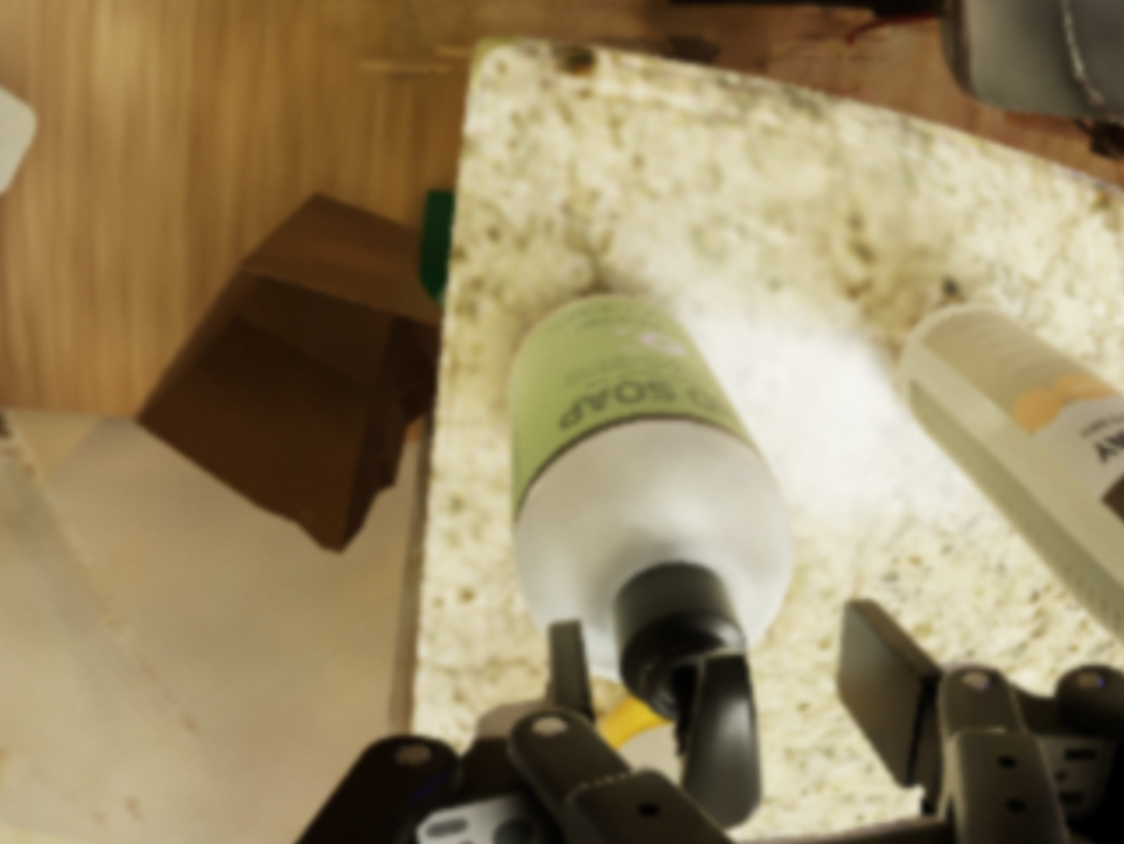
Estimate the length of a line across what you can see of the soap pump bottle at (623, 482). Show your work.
Real size ≈ 5.8 cm
Endpoints: (511, 515), (755, 444)
Size in pixels = sqrt((755 - 511)^2 + (515 - 444)^2) = 254 px
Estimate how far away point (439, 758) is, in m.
0.110
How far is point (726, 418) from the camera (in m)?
0.196
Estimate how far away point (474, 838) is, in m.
0.112
